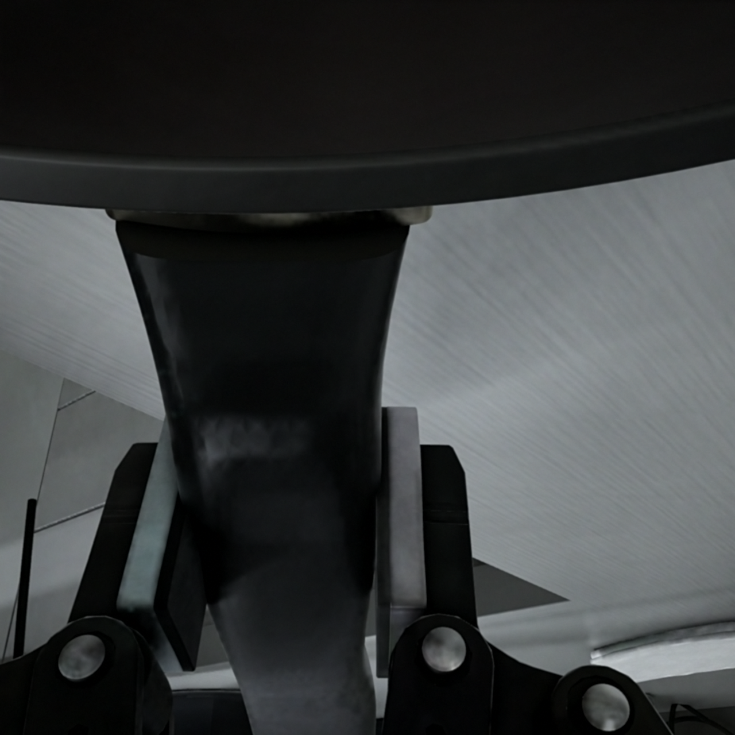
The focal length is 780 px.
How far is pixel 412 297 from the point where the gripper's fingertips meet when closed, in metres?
0.10

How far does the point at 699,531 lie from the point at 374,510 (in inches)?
13.68

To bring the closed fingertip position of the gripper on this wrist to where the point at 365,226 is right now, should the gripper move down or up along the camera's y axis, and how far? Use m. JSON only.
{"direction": "up", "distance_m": 0.029}

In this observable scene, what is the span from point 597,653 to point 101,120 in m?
0.69

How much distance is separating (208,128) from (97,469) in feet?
3.46

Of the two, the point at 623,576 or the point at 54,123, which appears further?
the point at 623,576

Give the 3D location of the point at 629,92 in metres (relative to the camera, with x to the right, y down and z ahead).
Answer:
(0.023, -0.024, 0.069)

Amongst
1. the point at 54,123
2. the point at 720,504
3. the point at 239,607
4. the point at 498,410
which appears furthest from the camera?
the point at 720,504

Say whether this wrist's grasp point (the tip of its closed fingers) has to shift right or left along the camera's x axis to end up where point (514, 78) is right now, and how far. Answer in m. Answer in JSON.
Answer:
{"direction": "right", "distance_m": 0.026}

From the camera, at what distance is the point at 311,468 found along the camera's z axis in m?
0.10

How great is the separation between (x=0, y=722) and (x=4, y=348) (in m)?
0.18

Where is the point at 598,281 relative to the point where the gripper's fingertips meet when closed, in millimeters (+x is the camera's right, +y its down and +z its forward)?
(78, -36, 86)

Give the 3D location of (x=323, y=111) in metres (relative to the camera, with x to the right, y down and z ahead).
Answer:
(-0.004, -0.024, 0.072)

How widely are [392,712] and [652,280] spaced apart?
0.542ft

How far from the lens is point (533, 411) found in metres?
0.29

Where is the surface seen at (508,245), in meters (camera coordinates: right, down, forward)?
(0.037, -0.032, 0.207)

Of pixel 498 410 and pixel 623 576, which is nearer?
pixel 498 410

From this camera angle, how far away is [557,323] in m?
0.24

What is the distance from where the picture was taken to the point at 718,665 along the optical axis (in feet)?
2.24

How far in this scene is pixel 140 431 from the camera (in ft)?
3.35

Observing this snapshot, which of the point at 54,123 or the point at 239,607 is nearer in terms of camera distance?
the point at 54,123

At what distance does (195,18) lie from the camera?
0.08 metres

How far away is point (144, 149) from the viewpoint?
70 millimetres

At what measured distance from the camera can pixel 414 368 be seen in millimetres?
262

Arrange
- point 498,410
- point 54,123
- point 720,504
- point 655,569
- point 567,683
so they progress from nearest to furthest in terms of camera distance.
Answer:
1. point 54,123
2. point 567,683
3. point 498,410
4. point 720,504
5. point 655,569

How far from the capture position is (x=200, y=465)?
102 millimetres
